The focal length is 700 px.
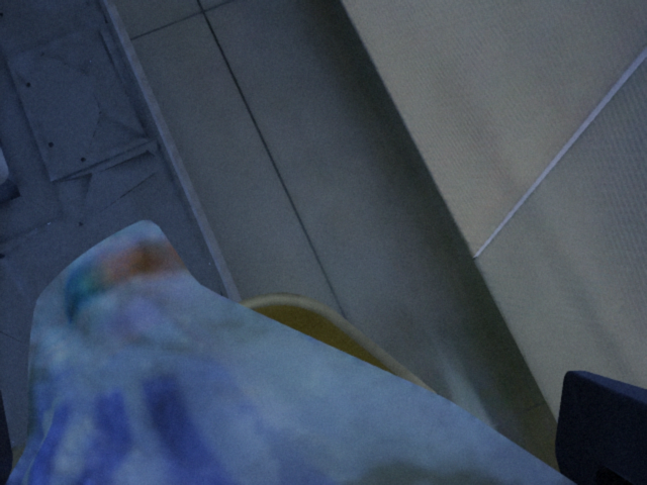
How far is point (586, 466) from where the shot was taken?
92 millimetres

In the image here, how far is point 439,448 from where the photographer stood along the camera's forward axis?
0.084 metres

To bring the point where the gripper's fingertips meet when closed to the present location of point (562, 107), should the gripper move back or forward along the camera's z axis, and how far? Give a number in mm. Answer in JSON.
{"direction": "forward", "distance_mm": 308}

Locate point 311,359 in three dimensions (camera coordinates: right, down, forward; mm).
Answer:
(-1, 14, 84)

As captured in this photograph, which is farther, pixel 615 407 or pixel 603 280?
pixel 603 280

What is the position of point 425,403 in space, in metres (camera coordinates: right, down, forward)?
(0.012, 0.020, 0.085)

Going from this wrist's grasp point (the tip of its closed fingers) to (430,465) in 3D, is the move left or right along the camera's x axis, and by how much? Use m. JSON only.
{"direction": "right", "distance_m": 0.019}

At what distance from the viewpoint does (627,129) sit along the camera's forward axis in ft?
1.179

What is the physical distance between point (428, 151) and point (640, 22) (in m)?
0.374

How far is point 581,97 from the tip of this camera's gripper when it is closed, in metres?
0.338

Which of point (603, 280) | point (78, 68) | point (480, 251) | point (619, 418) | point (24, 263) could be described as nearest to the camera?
point (619, 418)

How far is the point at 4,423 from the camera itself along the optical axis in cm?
10.4

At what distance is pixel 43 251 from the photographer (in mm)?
555

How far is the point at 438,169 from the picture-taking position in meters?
0.681

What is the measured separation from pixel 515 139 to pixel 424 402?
43.3 centimetres

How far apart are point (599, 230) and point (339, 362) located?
0.383 metres

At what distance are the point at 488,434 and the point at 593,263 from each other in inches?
15.69

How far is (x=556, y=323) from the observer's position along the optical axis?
1.819ft

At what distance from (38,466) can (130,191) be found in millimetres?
510

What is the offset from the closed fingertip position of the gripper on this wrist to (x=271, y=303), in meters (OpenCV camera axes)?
(-0.028, 0.015, 0.364)

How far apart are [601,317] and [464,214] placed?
0.685 feet

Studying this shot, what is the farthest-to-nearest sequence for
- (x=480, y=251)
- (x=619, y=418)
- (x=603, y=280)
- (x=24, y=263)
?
(x=480, y=251) → (x=24, y=263) → (x=603, y=280) → (x=619, y=418)

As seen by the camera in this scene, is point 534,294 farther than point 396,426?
Yes

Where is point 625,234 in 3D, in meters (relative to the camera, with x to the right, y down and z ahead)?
(0.174, -0.004, 0.402)

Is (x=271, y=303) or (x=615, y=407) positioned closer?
(x=615, y=407)

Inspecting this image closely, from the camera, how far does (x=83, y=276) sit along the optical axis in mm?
86

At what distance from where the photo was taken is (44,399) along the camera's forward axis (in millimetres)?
87
